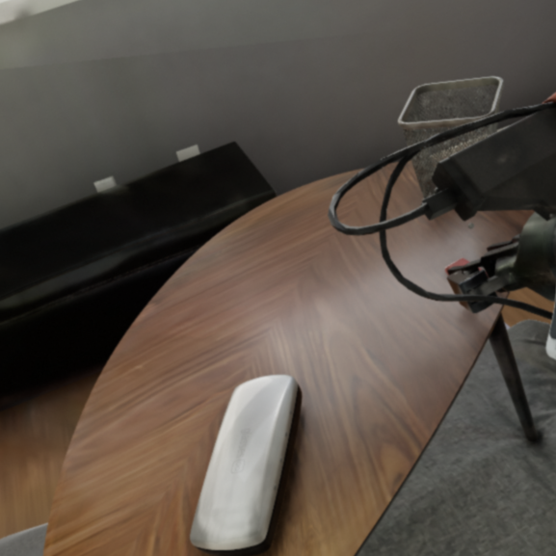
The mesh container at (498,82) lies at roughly 69.6 cm from the camera.
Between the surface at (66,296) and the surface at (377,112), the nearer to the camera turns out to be the surface at (66,296).
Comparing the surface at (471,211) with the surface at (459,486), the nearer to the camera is the surface at (471,211).
